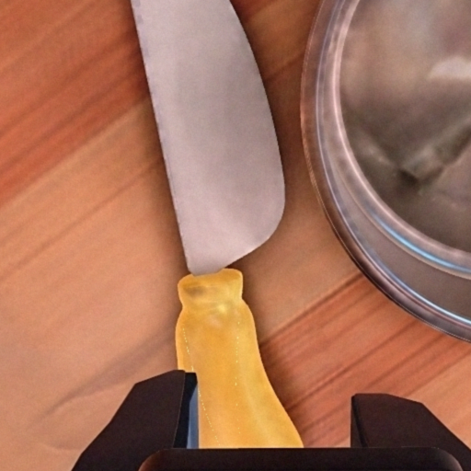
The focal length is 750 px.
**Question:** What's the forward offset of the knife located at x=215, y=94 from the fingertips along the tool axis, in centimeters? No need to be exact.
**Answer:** 3

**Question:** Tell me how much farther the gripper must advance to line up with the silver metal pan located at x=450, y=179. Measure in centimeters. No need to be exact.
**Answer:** 4

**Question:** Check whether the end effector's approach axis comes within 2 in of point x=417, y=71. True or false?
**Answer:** False

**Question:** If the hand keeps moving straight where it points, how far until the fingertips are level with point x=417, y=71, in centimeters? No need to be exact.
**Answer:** 4

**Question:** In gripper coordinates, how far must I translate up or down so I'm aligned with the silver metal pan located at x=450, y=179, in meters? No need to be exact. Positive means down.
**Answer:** -0.04

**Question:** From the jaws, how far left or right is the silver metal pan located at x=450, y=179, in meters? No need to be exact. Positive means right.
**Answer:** 0.04

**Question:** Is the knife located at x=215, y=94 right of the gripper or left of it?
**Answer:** left

